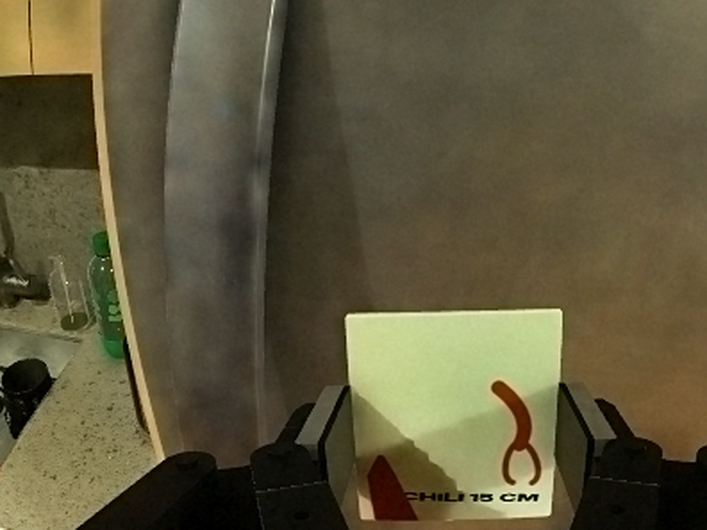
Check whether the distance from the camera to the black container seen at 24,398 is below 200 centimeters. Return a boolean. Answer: true
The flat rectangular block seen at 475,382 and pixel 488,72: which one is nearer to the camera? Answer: Should be the flat rectangular block seen at 475,382.
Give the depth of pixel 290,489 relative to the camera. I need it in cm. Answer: I'd say 8.8 centimeters.
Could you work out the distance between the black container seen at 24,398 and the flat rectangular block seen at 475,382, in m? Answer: Close to 1.065 meters.
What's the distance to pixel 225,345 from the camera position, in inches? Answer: Estimated at 8.1 inches.
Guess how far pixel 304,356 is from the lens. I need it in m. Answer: Close to 0.256 meters.
